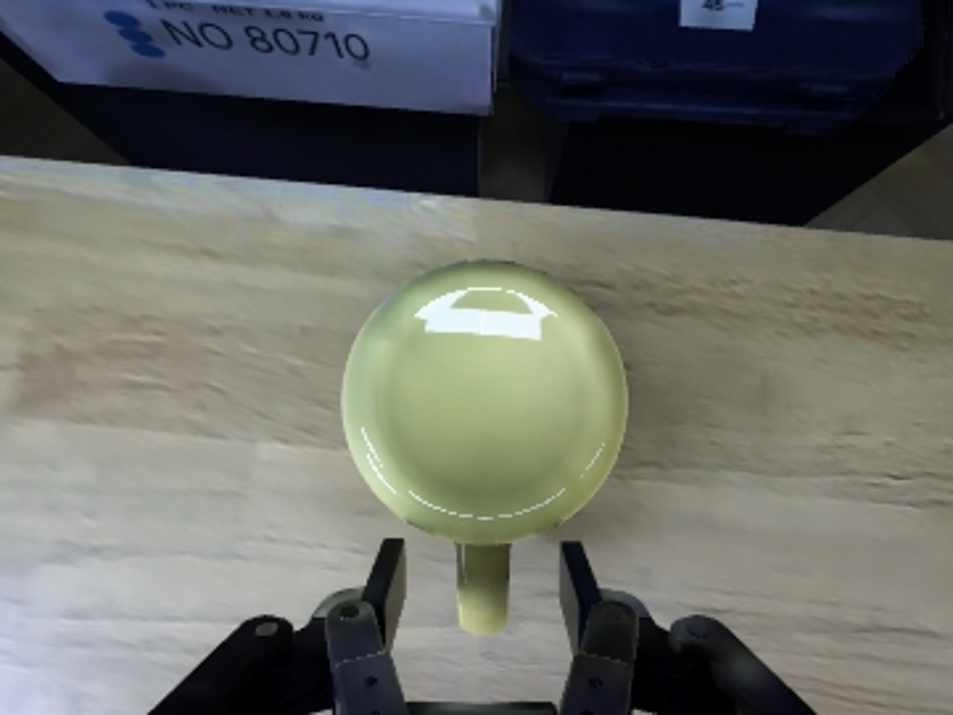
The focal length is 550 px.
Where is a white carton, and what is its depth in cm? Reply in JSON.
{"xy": [355, 6], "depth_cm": 41.8}
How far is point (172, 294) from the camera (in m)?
0.249
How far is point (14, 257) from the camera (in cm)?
25.2
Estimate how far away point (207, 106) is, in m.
0.687
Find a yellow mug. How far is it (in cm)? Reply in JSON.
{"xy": [481, 441], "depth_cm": 15.6}
